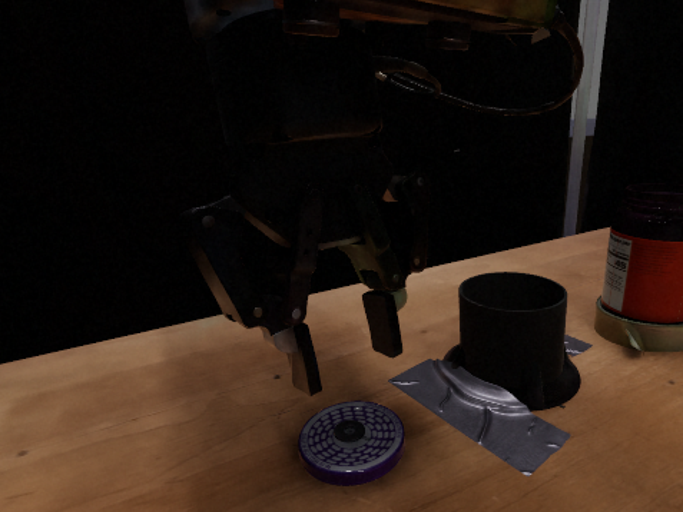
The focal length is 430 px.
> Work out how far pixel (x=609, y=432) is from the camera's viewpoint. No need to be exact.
Around 25 cm
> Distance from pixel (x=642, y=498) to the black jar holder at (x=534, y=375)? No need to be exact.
Around 9 cm
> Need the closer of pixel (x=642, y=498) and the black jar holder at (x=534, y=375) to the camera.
Pixel (x=642, y=498)
